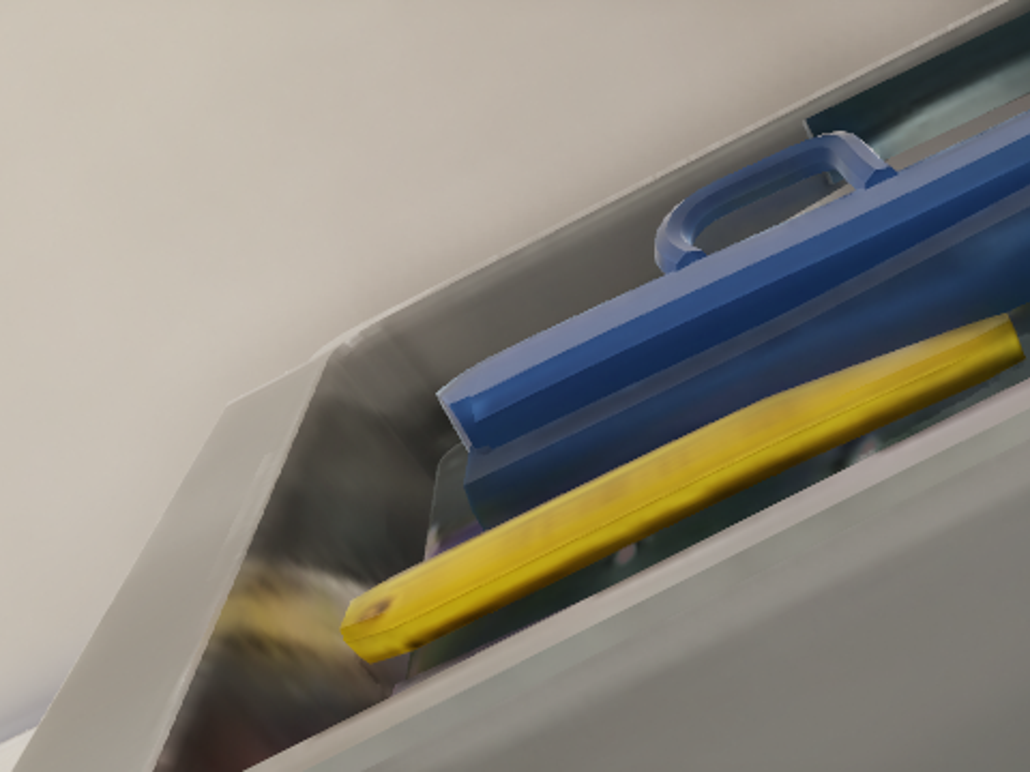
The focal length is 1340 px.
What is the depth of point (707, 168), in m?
0.199
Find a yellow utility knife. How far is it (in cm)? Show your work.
Position in the image: (668, 485)
Opposite edges: (343, 639), (1012, 324)
Apparent span = √((1012 − 343)² + (639 − 324)²) = 739 px
Actual span ≈ 7.8 cm
Distance = focal length × actual span / apparent span = 1340 × 7.8 / 739 = 14.1 cm
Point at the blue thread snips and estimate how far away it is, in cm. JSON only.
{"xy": [936, 264], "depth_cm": 14.7}
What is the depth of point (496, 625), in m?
0.145
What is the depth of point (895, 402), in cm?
14.0
